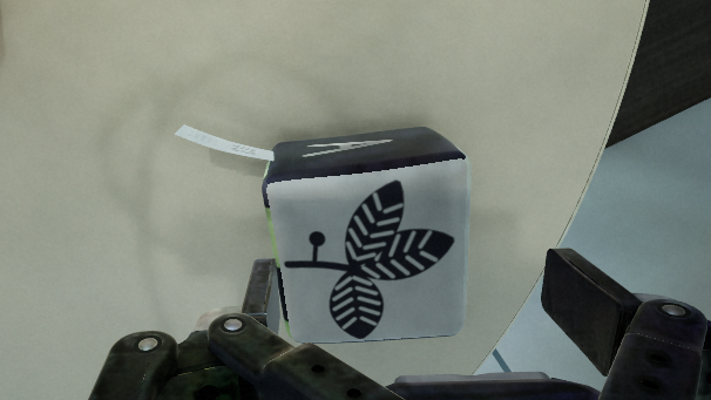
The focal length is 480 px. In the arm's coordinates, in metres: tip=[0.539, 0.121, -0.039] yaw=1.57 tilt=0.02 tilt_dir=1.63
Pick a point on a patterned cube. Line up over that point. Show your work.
Patterned cube: at (337, 244)
Spot straight below the gripper: (393, 245)
Offset right in the image ≈ -0.022 m
Offset up in the image ≈ 0.001 m
Image right, in the arm's axes = (cos(yaw), sin(yaw)) = (cos(1.57), sin(1.57)) = (0.001, 1.000)
Image up, in the arm's axes = (-sin(yaw), cos(yaw)) = (-1.000, 0.001)
Move = offset right * image right + offset up * image up = -0.022 * (0.001, 1.000) + 0.001 * (-1.000, 0.001) = (-0.001, -0.022) m
Goal = tip + move = (0.539, 0.121) + (-0.001, -0.022) = (0.538, 0.099) m
Length of the move = sqrt((-0.001)^2 + (-0.022)^2) = 0.022 m
Lined up to begin with (within 0.02 m)? 0.022 >= 0.02, so no
